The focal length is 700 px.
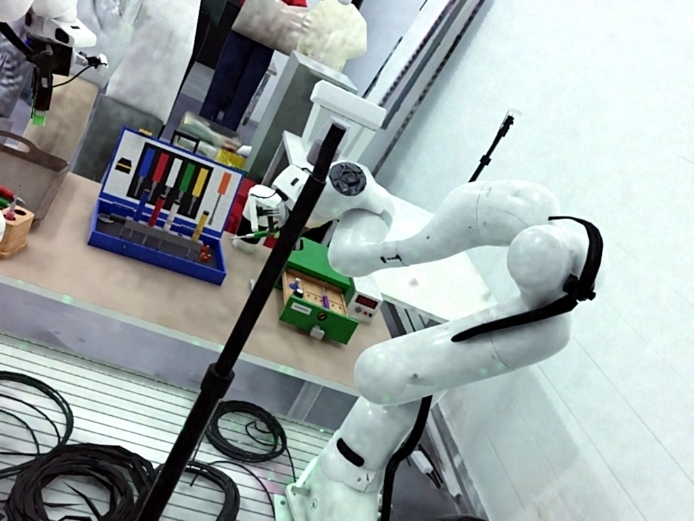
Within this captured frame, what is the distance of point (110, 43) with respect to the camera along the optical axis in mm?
2972

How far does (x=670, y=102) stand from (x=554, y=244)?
7.009 feet

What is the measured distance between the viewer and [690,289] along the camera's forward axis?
93.61 inches

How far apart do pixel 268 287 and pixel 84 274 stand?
0.76m

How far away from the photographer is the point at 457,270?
2714mm

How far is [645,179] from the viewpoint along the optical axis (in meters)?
2.78

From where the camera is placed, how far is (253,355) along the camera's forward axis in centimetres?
146.3

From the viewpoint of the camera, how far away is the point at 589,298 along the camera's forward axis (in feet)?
3.32

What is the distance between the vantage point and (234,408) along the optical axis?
1495 mm

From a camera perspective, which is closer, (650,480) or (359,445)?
(359,445)

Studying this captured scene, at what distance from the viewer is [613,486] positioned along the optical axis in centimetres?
237.9

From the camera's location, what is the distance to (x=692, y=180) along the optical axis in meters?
2.55

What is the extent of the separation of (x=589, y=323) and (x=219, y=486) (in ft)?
6.29

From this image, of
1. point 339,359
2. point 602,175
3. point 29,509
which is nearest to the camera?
point 29,509

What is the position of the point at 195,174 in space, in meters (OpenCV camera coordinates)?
(-0.376, -0.214, 1.747)

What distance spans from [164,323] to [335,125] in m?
0.79

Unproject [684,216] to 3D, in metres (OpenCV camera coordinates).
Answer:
(1.208, -0.157, 2.522)

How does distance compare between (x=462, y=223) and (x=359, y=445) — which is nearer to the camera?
(x=462, y=223)

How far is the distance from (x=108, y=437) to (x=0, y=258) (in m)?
0.40

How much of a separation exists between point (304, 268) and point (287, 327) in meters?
0.20

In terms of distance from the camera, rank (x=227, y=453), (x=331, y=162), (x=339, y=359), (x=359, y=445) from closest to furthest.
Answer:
(x=331, y=162), (x=359, y=445), (x=227, y=453), (x=339, y=359)

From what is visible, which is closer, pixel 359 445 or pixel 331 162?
pixel 331 162

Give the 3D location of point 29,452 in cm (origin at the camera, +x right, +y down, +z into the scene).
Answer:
(-51.8, 31.2, 114.8)
